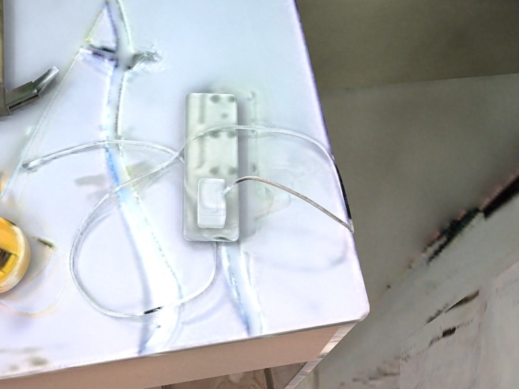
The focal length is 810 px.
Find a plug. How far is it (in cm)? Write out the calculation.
Pixel: (211, 213)
Edge pixels: (198, 203), (226, 203)
Size in the image = 226 − 198 = 28 px
Actual size ≈ 2.5 cm
Depth = focal length × actual size ÷ size in the image = 810 × 2.5 ÷ 28 = 72.3 cm
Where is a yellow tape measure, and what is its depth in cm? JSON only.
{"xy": [1, 246], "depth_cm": 72.4}
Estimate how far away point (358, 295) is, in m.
0.746
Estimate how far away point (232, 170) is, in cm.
76.6
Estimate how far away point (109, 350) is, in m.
0.724
